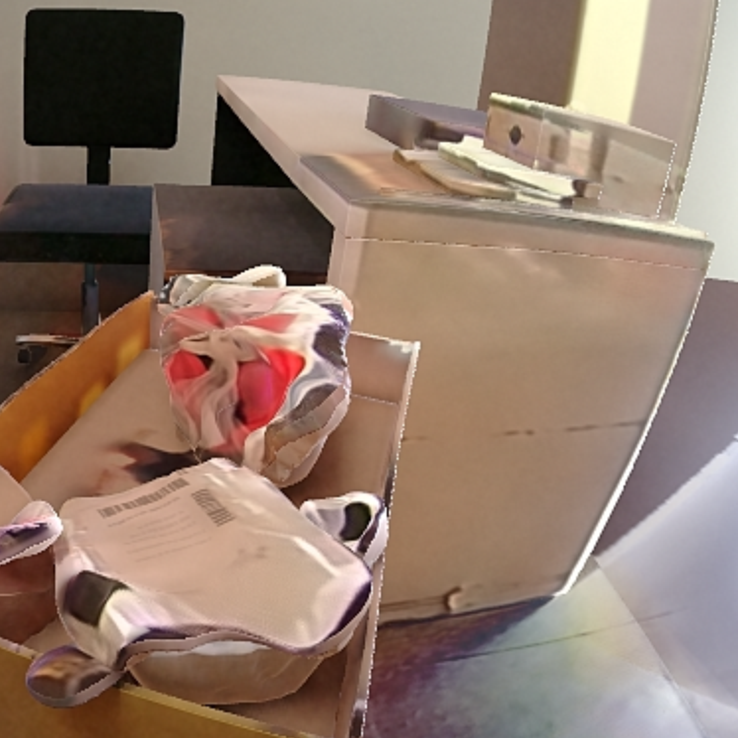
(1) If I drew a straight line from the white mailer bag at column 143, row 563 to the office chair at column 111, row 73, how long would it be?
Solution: approx. 58.3 inches
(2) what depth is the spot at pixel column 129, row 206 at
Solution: approx. 55.6 inches
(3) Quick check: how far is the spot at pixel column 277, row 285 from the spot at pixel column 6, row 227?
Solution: approx. 36.7 inches
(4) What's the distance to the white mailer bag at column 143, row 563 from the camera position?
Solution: approx. 11.8 inches
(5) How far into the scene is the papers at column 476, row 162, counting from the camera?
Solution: approx. 32.2 inches
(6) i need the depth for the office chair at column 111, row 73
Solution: approx. 56.3 inches
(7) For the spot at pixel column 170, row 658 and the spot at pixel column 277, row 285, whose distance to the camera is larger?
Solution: the spot at pixel column 277, row 285
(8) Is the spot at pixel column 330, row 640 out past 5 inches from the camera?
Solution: yes
